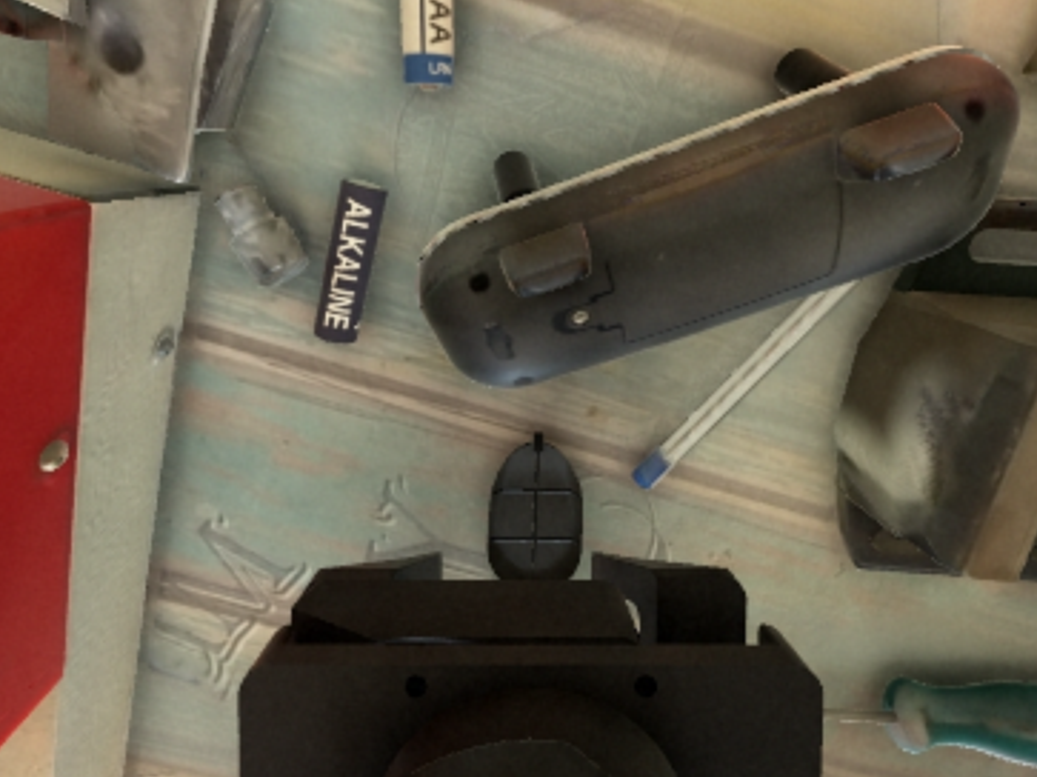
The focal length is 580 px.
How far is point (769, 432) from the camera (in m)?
0.203
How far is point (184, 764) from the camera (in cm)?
25.5
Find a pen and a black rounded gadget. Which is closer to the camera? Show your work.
Pen: at (798, 327), depth: about 18.3 cm
Black rounded gadget: at (798, 192), depth: about 13.4 cm
Comparison: 13.4 < 18.3
Answer: black rounded gadget
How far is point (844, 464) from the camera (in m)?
0.200
